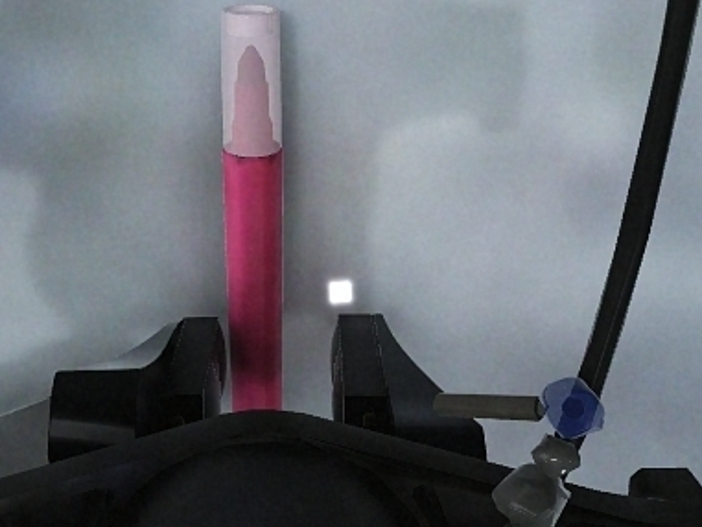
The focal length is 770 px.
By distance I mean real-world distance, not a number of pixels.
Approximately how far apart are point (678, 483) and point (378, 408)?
0.06 meters

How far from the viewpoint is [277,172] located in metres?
0.19

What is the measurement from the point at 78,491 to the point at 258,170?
0.09 metres

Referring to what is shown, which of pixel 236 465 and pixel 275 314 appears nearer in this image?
pixel 236 465

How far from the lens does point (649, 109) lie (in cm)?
8.1

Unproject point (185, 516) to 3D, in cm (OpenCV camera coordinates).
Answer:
(-2.4, 3.7, 11.0)

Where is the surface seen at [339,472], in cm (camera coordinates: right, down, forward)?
(-0.2, 3.3, 12.3)

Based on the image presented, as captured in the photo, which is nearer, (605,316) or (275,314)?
(605,316)

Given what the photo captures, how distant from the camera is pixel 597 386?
0.10 metres

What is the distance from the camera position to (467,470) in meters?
0.13

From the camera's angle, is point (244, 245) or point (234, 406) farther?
point (234, 406)

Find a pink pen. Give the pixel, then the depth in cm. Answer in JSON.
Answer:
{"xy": [264, 245], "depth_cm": 19.3}

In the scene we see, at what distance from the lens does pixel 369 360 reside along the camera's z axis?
191 millimetres

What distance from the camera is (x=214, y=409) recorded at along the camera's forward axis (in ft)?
0.59

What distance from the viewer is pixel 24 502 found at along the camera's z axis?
0.13 meters

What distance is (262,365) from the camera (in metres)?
0.21

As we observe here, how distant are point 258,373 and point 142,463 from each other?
89 mm
